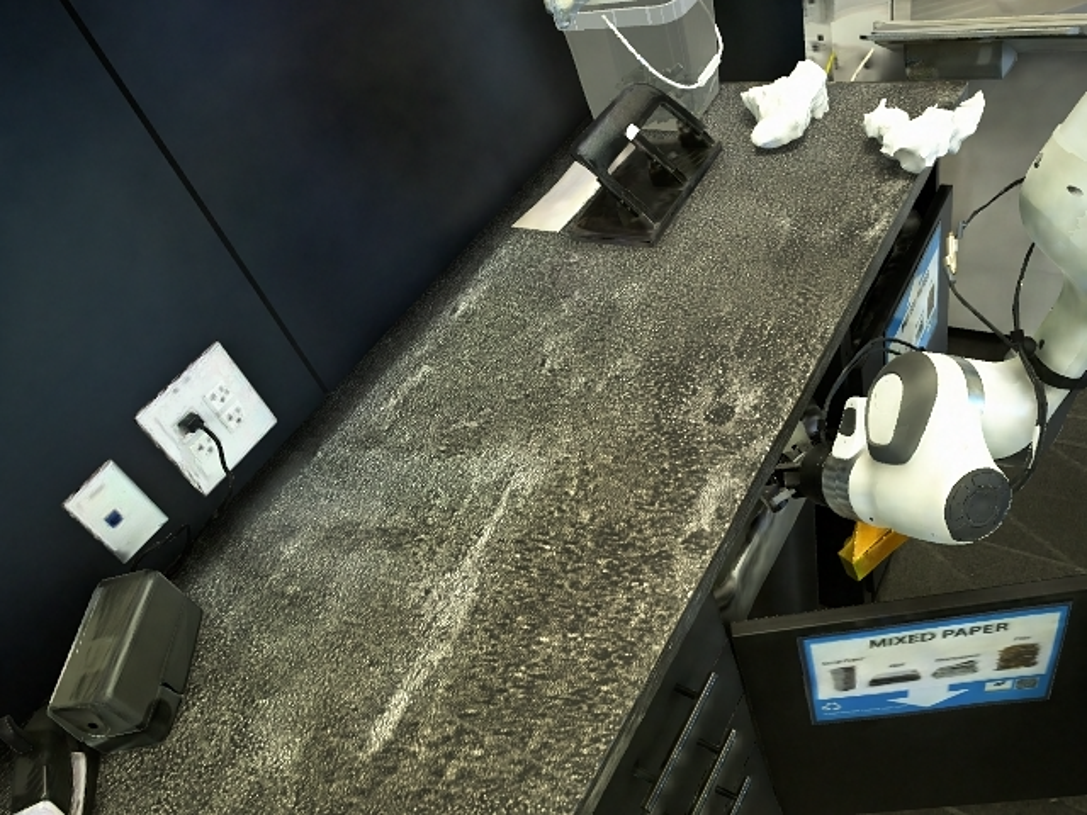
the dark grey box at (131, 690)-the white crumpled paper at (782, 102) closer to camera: dark grey box
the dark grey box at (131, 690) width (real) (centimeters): 12.3
